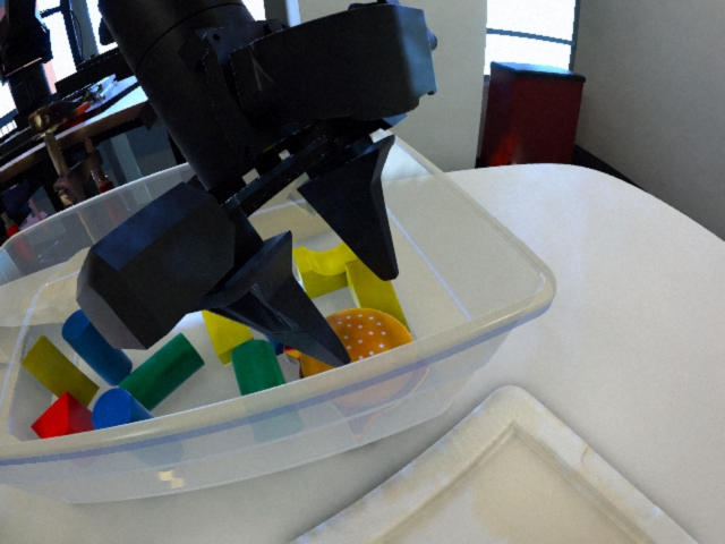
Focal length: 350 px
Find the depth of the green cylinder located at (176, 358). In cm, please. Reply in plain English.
Looks like 20.1 cm.
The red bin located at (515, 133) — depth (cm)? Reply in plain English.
The red bin located at (515, 133) sits about 176.3 cm away.
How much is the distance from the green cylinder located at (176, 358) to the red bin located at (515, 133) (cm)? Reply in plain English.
About 205.2 cm.
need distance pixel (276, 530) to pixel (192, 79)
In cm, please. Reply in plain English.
Close to 21.4 cm.
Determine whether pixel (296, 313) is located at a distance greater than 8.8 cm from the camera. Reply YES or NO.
YES
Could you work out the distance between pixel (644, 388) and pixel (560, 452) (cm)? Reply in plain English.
~9.9 cm
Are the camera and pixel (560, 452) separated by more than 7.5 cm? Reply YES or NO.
YES
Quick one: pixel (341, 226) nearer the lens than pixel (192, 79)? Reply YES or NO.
NO
